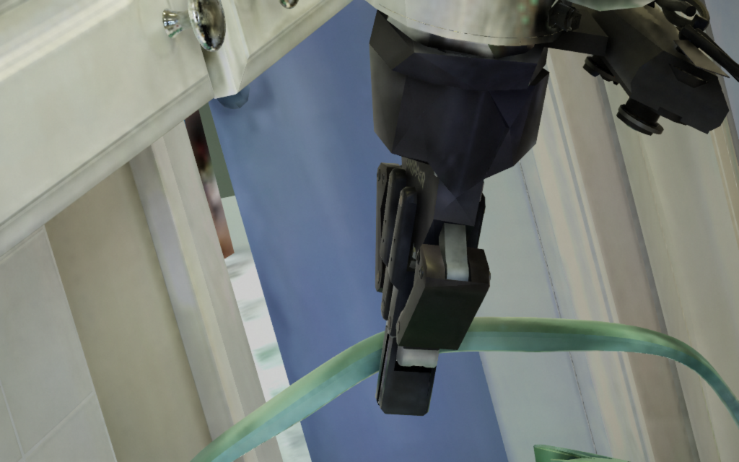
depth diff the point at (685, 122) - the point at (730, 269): -194.2 cm
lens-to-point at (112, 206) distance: 177.8 cm
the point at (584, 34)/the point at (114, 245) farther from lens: the point at (114, 245)
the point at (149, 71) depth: 110.1 cm
